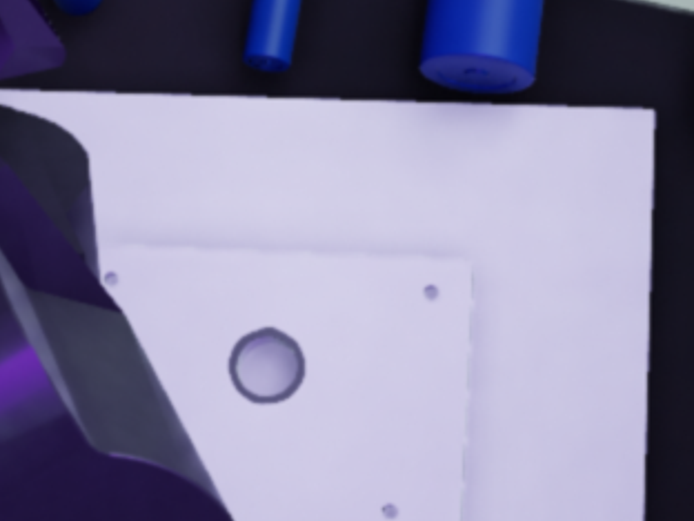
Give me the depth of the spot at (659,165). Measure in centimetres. 65.6
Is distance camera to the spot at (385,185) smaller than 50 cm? no
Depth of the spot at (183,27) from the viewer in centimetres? 67.9
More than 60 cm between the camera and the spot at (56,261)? no
